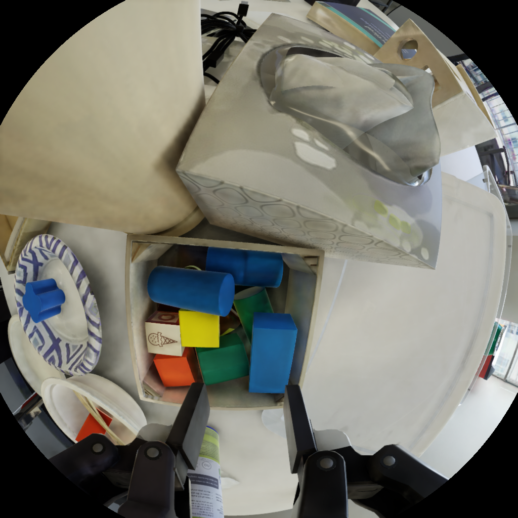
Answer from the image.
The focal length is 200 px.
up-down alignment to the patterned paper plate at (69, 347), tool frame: Down: 0.042 m.
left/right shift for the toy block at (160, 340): Left: 0.069 m.
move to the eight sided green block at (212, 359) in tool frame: Left: 0.029 m, down: 0.015 m, forward: 0.056 m.
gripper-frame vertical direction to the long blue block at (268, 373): Down.
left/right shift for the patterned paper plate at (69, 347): Left: 0.215 m.
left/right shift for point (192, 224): Left: 0.046 m.
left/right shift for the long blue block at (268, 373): Right: 0.013 m.
